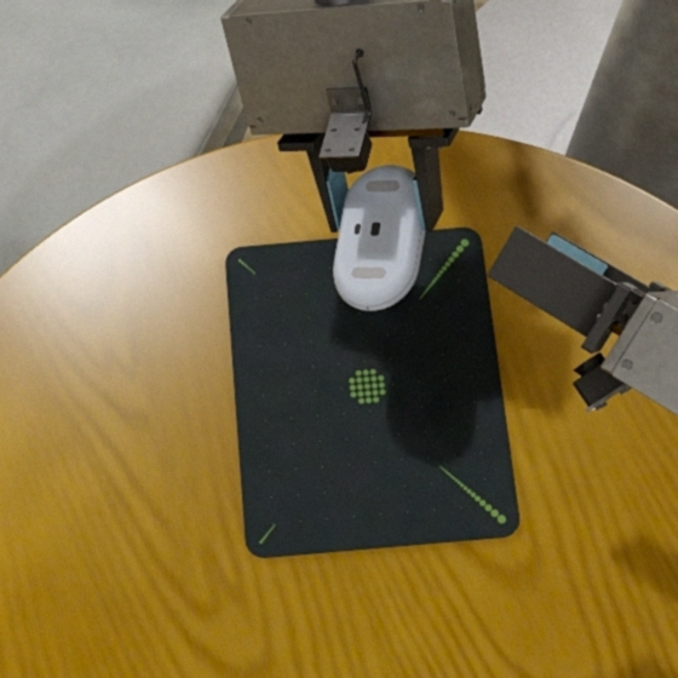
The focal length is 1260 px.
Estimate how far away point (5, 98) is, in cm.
137.1
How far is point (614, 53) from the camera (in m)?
1.124
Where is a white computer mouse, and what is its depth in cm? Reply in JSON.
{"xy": [374, 237], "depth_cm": 84.8}
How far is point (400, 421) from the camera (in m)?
0.956
